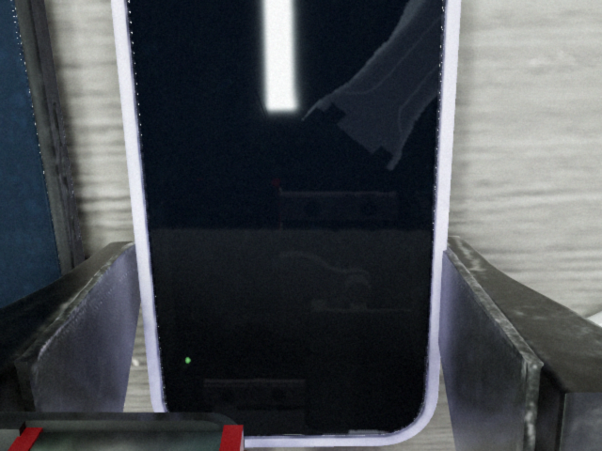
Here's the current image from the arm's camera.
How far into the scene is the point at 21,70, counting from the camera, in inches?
6.0
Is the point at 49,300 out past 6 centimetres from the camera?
Yes
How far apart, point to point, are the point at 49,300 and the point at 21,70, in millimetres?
60
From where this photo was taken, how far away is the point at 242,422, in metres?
0.170
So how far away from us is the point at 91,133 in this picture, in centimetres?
17.2
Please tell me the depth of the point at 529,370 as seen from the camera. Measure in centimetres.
10.2
